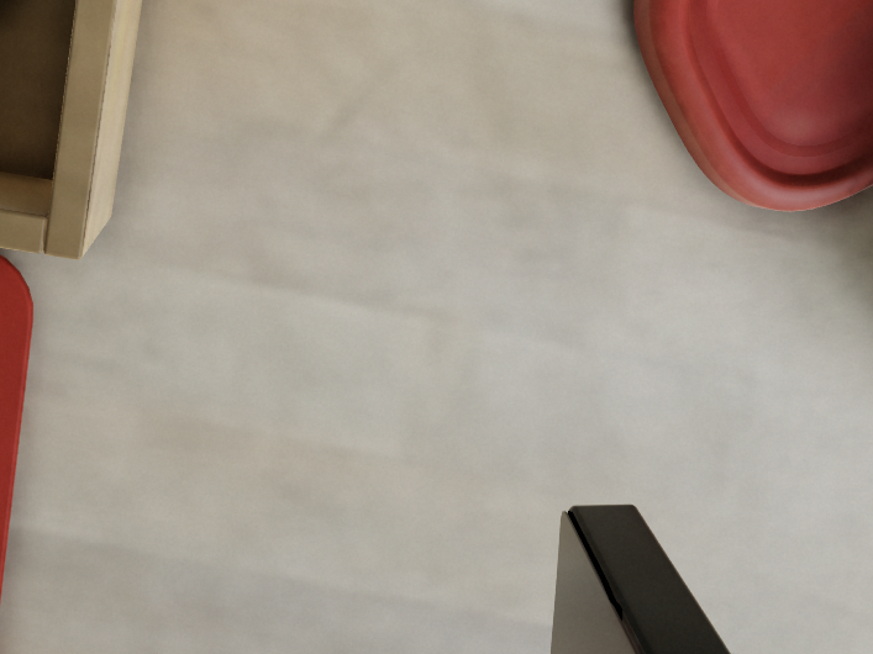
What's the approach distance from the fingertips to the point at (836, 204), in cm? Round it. ~13cm
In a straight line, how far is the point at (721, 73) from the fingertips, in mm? ~163mm
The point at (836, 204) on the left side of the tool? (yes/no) no
